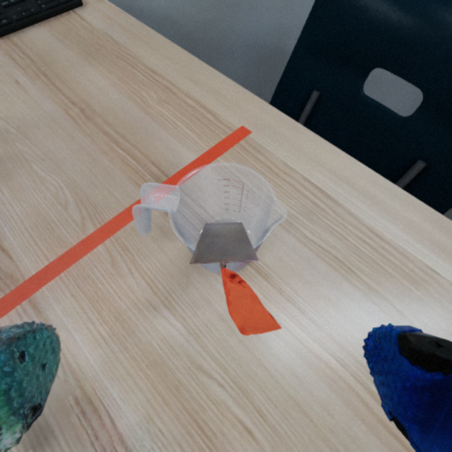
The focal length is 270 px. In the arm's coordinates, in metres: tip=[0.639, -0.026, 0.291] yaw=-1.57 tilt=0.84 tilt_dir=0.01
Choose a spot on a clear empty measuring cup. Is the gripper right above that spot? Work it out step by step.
Clear empty measuring cup: at (219, 197)
Going straight down, the gripper lands at: (224, 349)
Offset right in the picture ≈ -0.005 m
Offset up in the picture ≈ 0.148 m
Picture right, in the arm's axes = (cos(yaw), sin(yaw)) = (cos(-1.57), sin(-1.57)) = (0.001, -1.000)
Picture up, in the arm's axes = (-sin(yaw), cos(yaw)) = (1.000, 0.001)
Move = offset right * picture right + offset up * picture up = -0.005 * (0.001, -1.000) + 0.148 * (1.000, 0.001) = (0.148, 0.005) m
Goal = tip + move = (0.639, -0.026) + (0.148, 0.005) = (0.787, -0.021) m
Distance to move = sqrt(0.148^2 + 0.005^2) = 0.148 m
Lined up (within 0.02 m)? 0.148 >= 0.02, so no
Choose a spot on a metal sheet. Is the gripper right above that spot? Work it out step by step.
Metal sheet: at (233, 248)
Going straight down, the gripper lands at: (224, 349)
Offset right in the picture ≈ 0.008 m
Offset up in the picture ≈ 0.066 m
Picture right, in the arm's axes = (cos(yaw), sin(yaw)) = (cos(-1.57), sin(-1.57)) = (0.001, -1.000)
Picture up, in the arm's axes = (-sin(yaw), cos(yaw)) = (1.000, 0.001)
Move = offset right * picture right + offset up * picture up = 0.008 * (0.001, -1.000) + 0.066 * (1.000, 0.001) = (0.066, -0.008) m
Goal = tip + move = (0.639, -0.026) + (0.066, -0.008) = (0.705, -0.034) m
Distance to move = sqrt(0.066^2 + (-0.008)^2) = 0.066 m
Lined up (within 0.02 m)? 0.066 >= 0.02, so no
